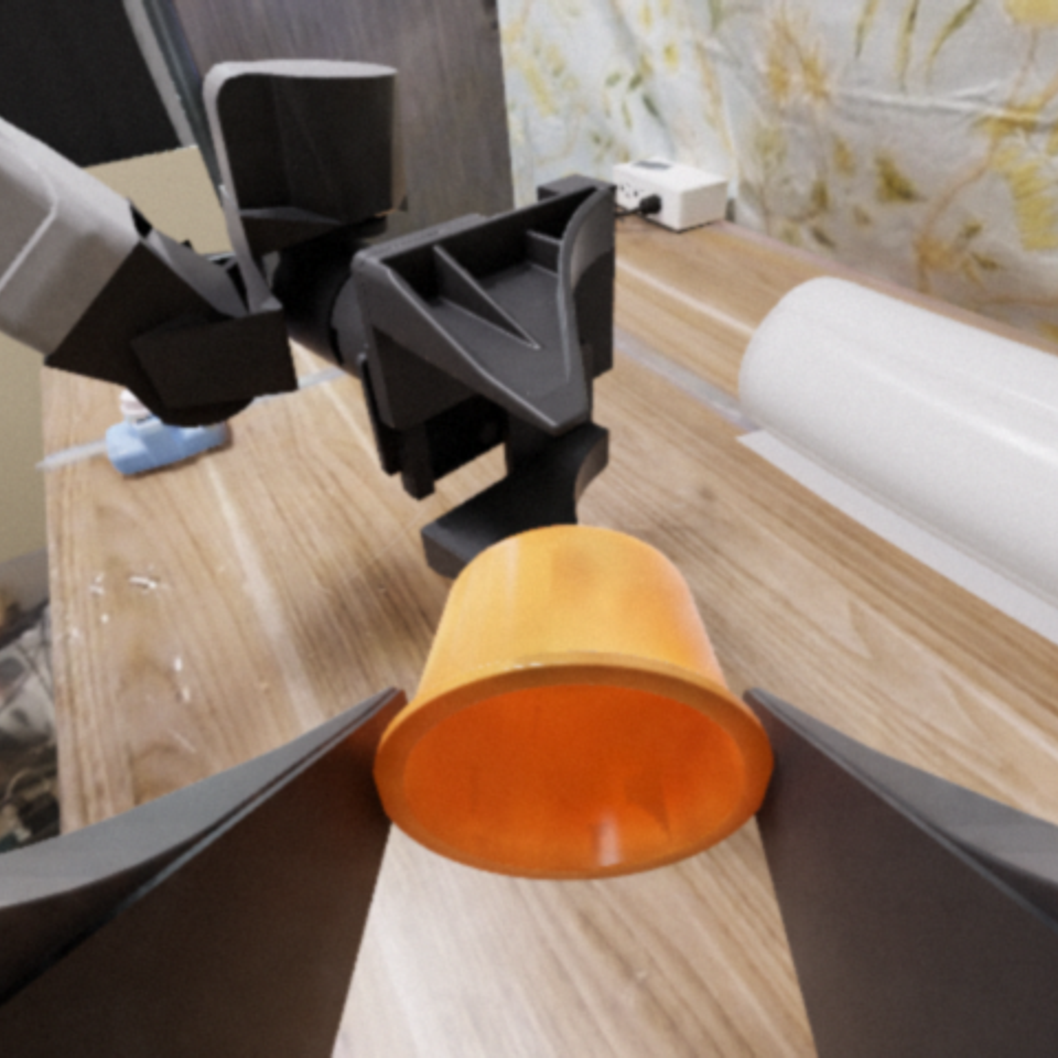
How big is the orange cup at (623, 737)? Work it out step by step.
Physical size ≈ 5.8 cm
Edges: (432, 647), (761, 802)
Size in the image = √((761 - 432)² + (802 - 647)²) = 364 px
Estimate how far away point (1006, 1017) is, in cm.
5.4
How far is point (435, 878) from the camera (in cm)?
29.0
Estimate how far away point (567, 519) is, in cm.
26.9
